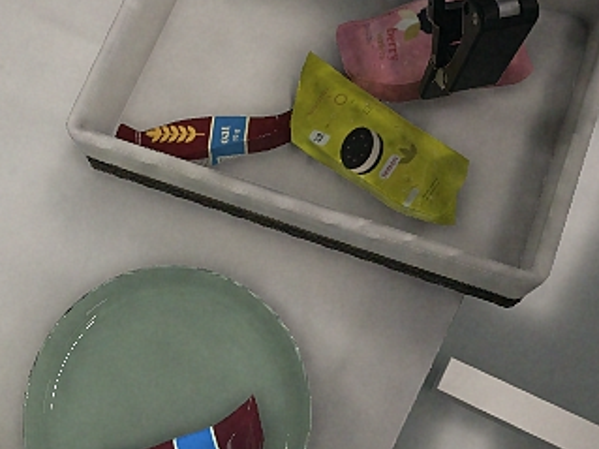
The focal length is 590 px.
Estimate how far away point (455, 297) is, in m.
0.368
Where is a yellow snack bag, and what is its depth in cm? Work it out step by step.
Position in the image: (374, 138)
Edge pixels: (296, 94), (456, 203)
Apparent size = sqrt((456 - 296)**2 + (203 - 94)**2) = 194 px
Actual size ~ 12.4 cm
Depth = focal length * actual size / apparent size = 590 * 12.4 / 194 = 37.7 cm
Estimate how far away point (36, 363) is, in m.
0.383
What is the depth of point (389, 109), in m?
0.383
